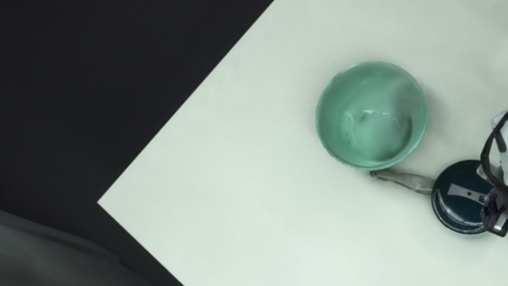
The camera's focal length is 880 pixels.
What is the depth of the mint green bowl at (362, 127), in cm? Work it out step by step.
Actual size ~ 16.7 cm
Edges: (315, 116), (428, 116)
Size in the image = 428 - 315 = 113 px
Depth = focal length * actual size / size in the image = 880 * 16.7 / 113 = 130.1 cm
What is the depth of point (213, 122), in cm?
144.5
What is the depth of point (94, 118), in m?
2.373
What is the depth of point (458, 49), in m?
1.371
